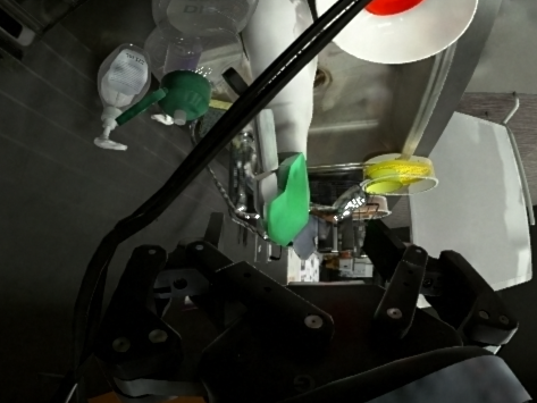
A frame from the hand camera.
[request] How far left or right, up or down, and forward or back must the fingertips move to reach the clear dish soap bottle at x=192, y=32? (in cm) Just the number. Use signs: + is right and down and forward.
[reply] (-6.2, -11.4, 0.7)
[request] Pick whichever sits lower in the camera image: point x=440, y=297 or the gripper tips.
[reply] point x=440, y=297
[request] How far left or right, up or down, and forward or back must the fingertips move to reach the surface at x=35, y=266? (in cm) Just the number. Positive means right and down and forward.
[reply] (-29.0, 10.3, 5.9)
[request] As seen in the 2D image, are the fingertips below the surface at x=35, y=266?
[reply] no
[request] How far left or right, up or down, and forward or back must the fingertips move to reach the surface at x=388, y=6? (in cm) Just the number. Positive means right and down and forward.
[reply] (13.4, -19.8, 14.0)
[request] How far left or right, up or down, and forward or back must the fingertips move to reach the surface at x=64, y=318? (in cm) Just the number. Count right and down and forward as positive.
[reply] (-27.5, 18.7, 5.7)
